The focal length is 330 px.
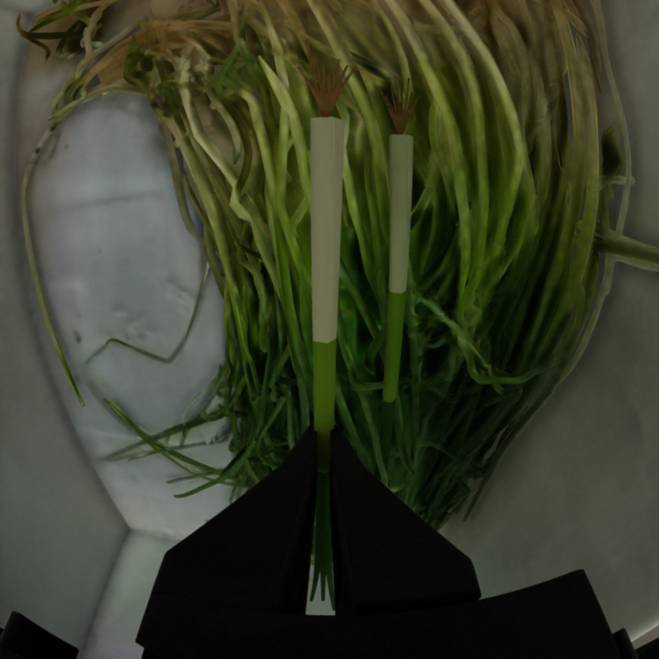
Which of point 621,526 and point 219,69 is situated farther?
point 219,69

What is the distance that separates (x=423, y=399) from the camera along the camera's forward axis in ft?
0.575

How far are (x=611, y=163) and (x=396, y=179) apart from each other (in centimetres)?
9.7

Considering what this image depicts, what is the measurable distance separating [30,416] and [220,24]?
0.298 m

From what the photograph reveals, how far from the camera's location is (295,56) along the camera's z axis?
0.104 meters

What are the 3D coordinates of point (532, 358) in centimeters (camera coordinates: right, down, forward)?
(10.9, 1.6, 15.4)

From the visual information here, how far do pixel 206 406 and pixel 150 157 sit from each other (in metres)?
0.173

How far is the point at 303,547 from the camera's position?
83 millimetres

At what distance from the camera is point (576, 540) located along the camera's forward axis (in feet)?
0.374

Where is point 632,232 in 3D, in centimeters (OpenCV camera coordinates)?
(13.6, -4.4, 9.9)

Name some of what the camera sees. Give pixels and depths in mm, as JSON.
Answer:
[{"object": "thin green stem", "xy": [55, 345], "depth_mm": 195}, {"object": "green onion", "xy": [331, 147], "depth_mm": 69}]

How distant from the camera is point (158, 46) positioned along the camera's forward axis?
0.102 m

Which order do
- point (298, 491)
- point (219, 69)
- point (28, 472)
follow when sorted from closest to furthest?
point (298, 491), point (219, 69), point (28, 472)

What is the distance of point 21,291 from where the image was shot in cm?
17.9

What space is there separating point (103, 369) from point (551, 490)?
0.319 metres

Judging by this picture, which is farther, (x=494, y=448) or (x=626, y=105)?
(x=494, y=448)

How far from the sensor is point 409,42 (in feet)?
0.341

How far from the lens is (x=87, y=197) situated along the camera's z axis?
0.163 m
